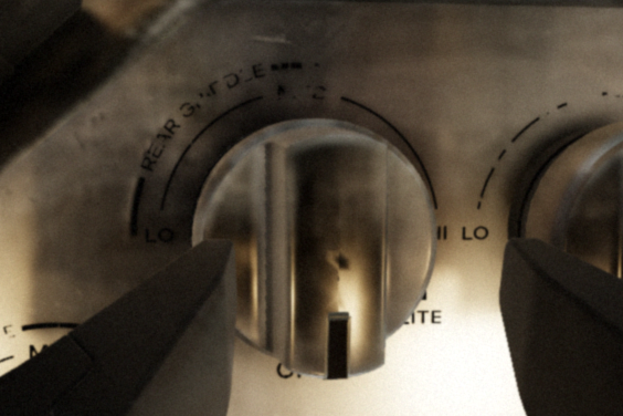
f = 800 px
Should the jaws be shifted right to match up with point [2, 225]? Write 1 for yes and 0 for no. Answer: 0
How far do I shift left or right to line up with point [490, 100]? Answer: 28 mm to the right
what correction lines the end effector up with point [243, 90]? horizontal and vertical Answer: 20 mm to the left; 11 mm up
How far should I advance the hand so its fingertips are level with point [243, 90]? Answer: 53 mm
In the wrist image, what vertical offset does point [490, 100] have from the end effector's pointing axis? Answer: 8 mm up
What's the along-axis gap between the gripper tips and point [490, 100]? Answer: 56 mm
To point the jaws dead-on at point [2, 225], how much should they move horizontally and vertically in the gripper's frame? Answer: 66 mm to the left; 11 mm down
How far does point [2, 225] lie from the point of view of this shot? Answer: 151 mm
